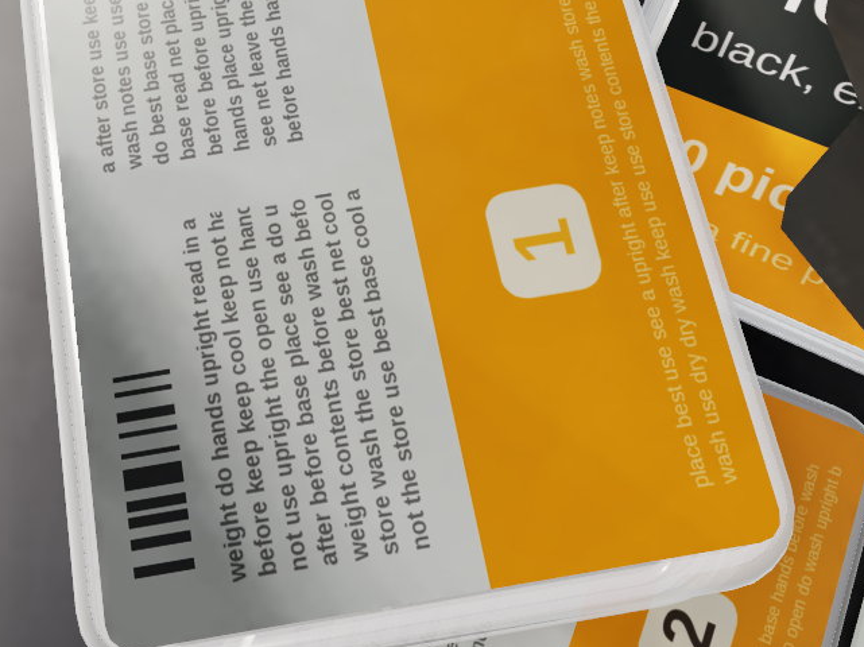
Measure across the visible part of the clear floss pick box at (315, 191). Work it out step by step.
Physical size ≈ 5.3 cm
Edges: (42, 239), (679, 129)
Size in pixels = √((679 - 42)² + (239 - 129)²) = 646 px
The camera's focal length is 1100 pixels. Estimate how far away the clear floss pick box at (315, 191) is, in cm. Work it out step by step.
Depth = focal length · physical size / size in pixels = 1100 · 5.3 / 646 = 9.0 cm
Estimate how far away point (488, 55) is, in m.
0.094
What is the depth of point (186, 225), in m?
0.090
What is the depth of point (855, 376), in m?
0.144
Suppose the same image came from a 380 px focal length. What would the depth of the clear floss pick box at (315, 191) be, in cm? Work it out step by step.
Depth = focal length · physical size / size in pixels = 380 · 5.3 / 646 = 3.1 cm
